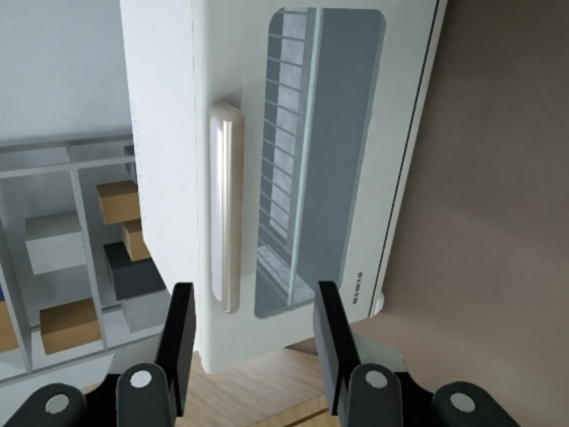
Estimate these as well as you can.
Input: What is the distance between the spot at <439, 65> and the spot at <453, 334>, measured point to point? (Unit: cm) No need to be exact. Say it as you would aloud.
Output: twenty-one centimetres
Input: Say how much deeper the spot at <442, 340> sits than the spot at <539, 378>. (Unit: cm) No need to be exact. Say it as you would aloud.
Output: seven centimetres
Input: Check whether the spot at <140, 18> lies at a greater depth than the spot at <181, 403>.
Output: yes
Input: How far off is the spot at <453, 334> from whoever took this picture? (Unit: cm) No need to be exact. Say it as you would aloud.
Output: thirty-five centimetres
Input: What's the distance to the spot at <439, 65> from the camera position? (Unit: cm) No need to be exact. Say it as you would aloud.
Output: thirty-one centimetres
